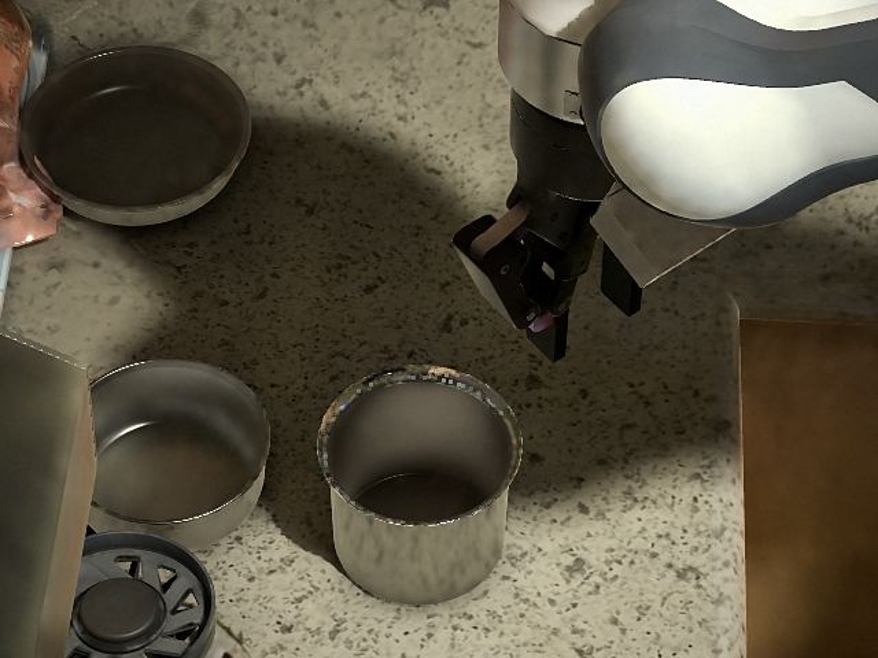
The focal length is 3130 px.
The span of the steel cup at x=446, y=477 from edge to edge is 0.1m.
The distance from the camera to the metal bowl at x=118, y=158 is 1.8m.
